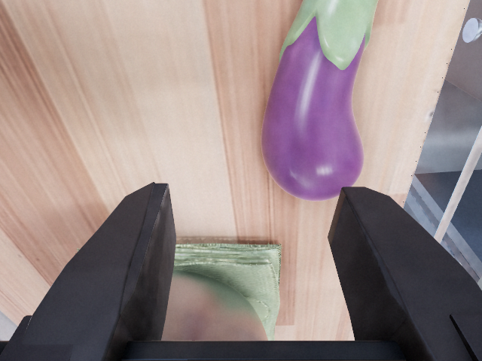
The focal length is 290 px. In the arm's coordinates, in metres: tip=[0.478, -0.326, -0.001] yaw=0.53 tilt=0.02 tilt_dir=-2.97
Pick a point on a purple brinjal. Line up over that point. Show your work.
Purple brinjal: pixel (321, 159)
Where the gripper would land: (252, 148)
Gap right in the image ≈ 0.022 m
Gap up in the image ≈ 0.008 m (measured in the arm's xy plane; from this camera angle, the point appears below the landing spot)
Image right, in the arm's axes = (cos(yaw), sin(yaw)) = (cos(0.53), sin(0.53)) = (0.863, 0.506)
Image up, in the arm's axes = (-sin(yaw), cos(yaw)) = (-0.506, 0.863)
Move = gap right * image right + gap up * image up = 0.022 * (0.863, 0.506) + 0.008 * (-0.506, 0.863) = (0.015, 0.018) m
Goal = tip + move = (0.478, -0.326) + (0.015, 0.018) = (0.493, -0.308) m
Length of the move = sqrt(0.015^2 + 0.018^2) = 0.023 m
Already lined up (within 0.02 m)? 0.023 >= 0.02, so no
